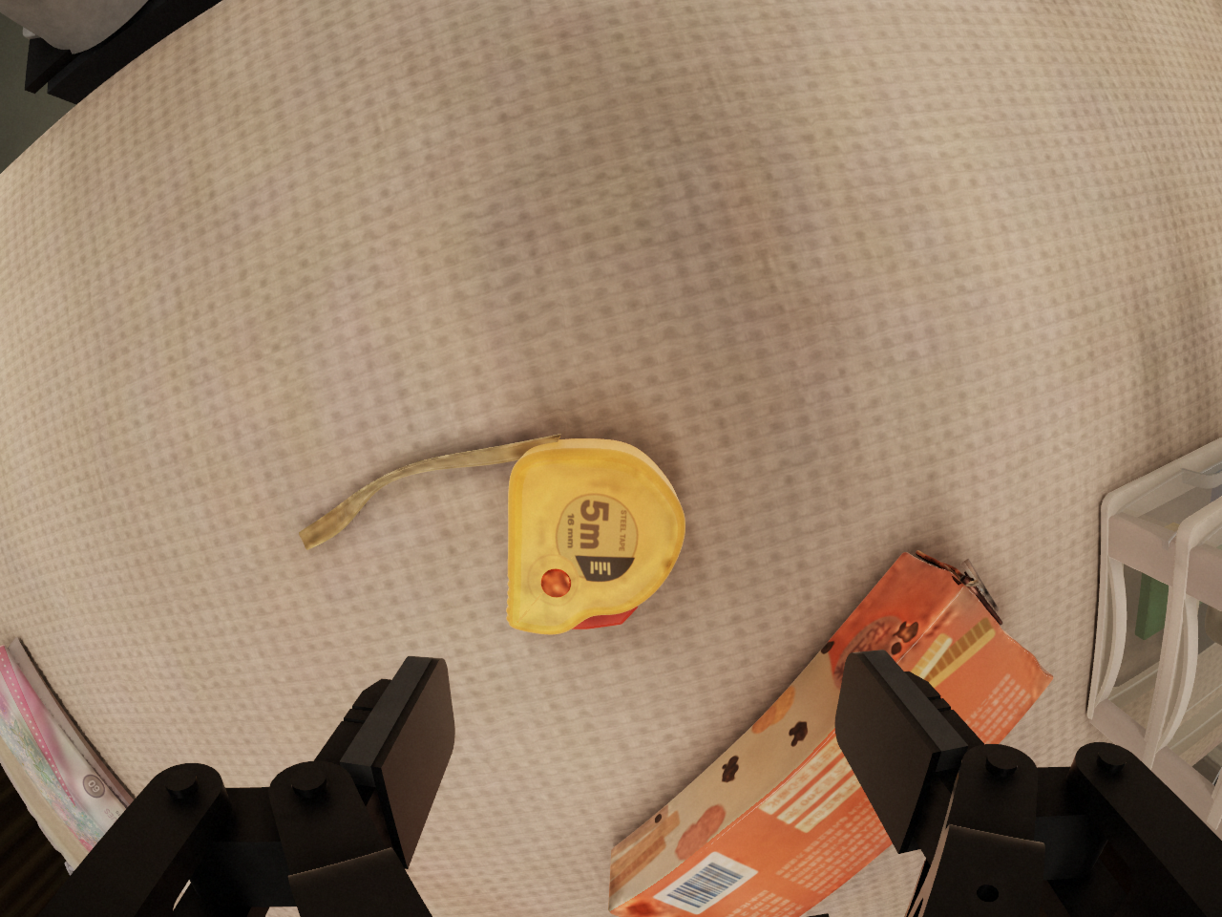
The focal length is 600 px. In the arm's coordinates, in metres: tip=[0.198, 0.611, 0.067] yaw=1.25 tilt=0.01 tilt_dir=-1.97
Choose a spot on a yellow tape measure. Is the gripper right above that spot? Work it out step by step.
Yellow tape measure: pixel (617, 537)
Where the gripper would land: (633, 541)
Offset right in the picture ~ -0.007 m
Offset up in the picture ~ 0.001 m
Picture right, in the arm's axes = (cos(yaw), sin(yaw)) = (cos(1.25), sin(1.25)) = (0.315, 0.949)
Picture up, in the arm's axes = (-sin(yaw), cos(yaw)) = (-0.949, 0.315)
Move = offset right * picture right + offset up * picture up = -0.007 * (0.315, 0.949) + 0.001 * (-0.949, 0.315) = (-0.003, -0.006) m
New position = tip + move = (0.198, 0.611) + (-0.003, -0.006) = (0.195, 0.605) m
Distance to move = sqrt((-0.003)**2 + (-0.006)**2) = 0.007 m
Lined up (within 0.02 m)? 0.007 < 0.02, so yes
